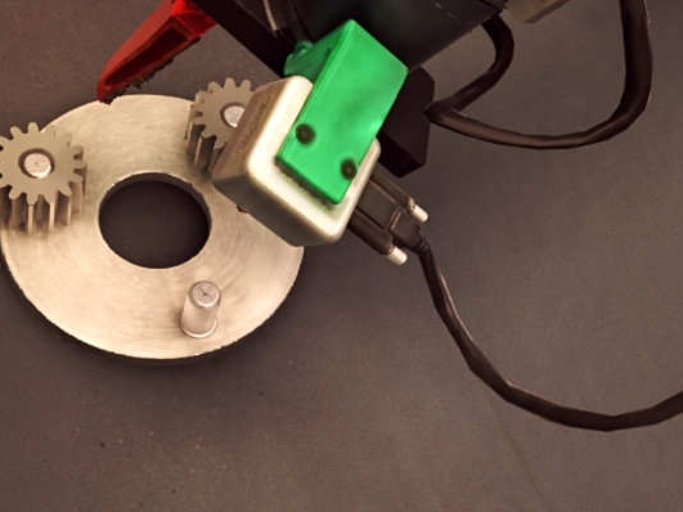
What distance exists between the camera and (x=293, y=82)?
42.4cm

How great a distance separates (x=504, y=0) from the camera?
1.396ft

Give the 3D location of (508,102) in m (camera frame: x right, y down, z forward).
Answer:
(0.086, -0.079, 0.685)

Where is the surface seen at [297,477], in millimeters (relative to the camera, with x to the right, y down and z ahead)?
(-18, 93, 561)

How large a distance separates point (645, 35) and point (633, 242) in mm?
239

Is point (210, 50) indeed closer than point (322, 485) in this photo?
No

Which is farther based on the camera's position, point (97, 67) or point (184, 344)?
point (97, 67)

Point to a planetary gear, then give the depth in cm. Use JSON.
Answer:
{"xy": [30, 203], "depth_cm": 55.7}

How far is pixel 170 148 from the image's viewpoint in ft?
2.02

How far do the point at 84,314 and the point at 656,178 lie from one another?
0.30m

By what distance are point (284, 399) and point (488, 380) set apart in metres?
0.16

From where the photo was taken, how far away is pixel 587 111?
2.275 ft

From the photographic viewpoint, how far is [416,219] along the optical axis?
1.487 ft

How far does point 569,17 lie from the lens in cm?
72.3

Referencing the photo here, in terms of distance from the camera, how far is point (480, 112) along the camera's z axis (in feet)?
2.22

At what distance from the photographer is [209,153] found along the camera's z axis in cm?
60.7

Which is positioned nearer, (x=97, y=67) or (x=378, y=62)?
(x=378, y=62)

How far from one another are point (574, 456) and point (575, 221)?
0.405 ft
